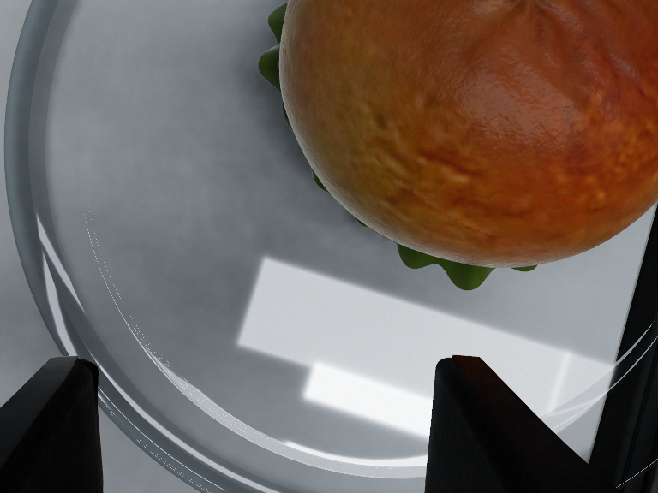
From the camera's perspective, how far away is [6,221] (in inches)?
11.27

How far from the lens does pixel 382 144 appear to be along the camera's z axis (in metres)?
0.192

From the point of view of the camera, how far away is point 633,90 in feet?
0.605

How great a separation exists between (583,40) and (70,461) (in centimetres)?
13.2

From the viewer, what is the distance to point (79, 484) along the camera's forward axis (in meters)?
0.108

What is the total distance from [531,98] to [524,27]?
0.048ft

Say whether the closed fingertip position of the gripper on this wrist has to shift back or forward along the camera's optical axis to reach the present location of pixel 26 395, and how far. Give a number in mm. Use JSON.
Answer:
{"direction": "back", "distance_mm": 19}

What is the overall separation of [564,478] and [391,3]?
0.401 ft

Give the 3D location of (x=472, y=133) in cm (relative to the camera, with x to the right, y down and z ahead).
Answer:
(3.0, -2.3, 18.4)

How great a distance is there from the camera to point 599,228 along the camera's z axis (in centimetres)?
20.0

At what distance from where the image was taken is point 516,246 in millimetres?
200

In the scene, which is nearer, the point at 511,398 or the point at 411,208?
the point at 511,398

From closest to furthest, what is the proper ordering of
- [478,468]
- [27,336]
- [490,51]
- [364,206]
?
1. [478,468]
2. [490,51]
3. [364,206]
4. [27,336]

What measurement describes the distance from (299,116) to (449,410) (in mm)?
112

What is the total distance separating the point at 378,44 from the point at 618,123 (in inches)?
2.07

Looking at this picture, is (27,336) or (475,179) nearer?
(475,179)

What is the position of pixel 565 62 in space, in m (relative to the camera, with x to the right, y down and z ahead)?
(0.048, -0.038, 0.182)

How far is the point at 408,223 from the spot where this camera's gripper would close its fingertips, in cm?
8.7

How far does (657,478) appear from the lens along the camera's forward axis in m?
0.632

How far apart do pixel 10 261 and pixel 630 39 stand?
20.0 cm

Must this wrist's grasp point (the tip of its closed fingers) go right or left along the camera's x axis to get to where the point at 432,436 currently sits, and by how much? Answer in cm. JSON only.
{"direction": "right", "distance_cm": 2.3}

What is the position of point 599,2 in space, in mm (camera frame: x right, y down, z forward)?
(55, -50, 183)

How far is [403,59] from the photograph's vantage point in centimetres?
18.5

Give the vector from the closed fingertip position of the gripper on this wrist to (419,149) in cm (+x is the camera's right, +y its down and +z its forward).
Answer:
(2.8, -4.3, 6.6)

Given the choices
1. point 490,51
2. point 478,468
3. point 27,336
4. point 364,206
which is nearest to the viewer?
point 478,468

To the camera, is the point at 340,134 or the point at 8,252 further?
the point at 8,252

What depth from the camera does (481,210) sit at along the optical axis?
19.2cm
